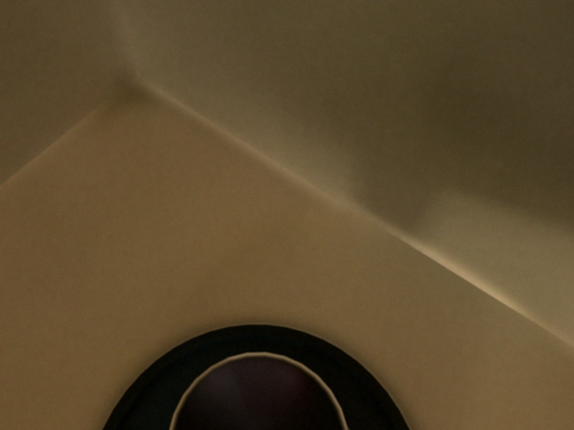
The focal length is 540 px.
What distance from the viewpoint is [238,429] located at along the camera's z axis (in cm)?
6.2

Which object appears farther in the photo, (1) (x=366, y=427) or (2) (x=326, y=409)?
(1) (x=366, y=427)

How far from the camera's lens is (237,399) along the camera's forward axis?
63mm

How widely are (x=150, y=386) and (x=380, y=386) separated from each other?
6.4cm

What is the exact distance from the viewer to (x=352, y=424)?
0.486 feet

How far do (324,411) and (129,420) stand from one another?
0.101 metres

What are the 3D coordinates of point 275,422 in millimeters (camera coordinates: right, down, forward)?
(-1, 24, 62)

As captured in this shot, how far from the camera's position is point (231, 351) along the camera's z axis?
15.7 cm

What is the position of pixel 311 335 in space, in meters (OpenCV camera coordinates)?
(0.007, 0.035, 0.159)

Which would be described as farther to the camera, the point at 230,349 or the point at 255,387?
the point at 230,349

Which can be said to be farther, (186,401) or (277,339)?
(277,339)

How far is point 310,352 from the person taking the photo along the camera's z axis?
6.22 inches

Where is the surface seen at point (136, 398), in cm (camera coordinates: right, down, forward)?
(-4.2, 5.1, 14.8)

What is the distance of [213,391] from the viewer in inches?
2.51

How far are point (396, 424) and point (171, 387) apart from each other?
62mm

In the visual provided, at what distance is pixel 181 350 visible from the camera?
0.155 metres

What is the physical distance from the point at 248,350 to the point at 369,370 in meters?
0.035

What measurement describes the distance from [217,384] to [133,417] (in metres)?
0.096

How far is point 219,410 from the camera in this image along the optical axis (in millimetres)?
63

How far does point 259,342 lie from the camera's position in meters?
0.159
